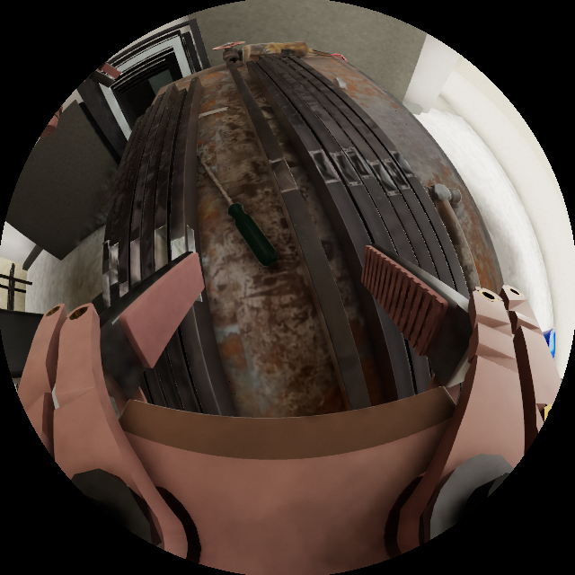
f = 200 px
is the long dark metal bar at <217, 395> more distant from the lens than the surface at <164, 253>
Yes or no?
no
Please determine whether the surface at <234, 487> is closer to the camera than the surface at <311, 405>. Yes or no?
yes
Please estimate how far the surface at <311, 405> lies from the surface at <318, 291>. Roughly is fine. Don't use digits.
twelve centimetres
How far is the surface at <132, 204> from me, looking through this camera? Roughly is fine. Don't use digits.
nineteen centimetres
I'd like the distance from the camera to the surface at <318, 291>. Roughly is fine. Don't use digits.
sixteen centimetres
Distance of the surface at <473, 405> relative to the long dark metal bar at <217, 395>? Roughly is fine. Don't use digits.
nineteen centimetres
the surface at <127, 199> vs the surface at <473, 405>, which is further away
the surface at <127, 199>
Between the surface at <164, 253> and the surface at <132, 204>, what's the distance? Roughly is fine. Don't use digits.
ten centimetres
